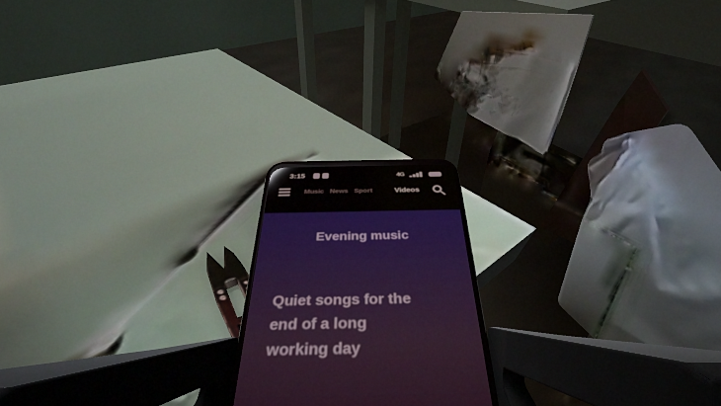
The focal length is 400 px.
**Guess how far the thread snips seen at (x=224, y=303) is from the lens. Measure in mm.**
I'd estimate 230 millimetres.

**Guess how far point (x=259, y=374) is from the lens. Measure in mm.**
I'd estimate 114 millimetres.

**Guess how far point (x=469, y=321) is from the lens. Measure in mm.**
I'd estimate 120 millimetres.

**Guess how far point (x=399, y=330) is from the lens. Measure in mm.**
I'd estimate 119 millimetres.

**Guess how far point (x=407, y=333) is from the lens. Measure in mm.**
I'd estimate 118 millimetres.

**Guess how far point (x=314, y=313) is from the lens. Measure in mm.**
I'd estimate 123 millimetres.

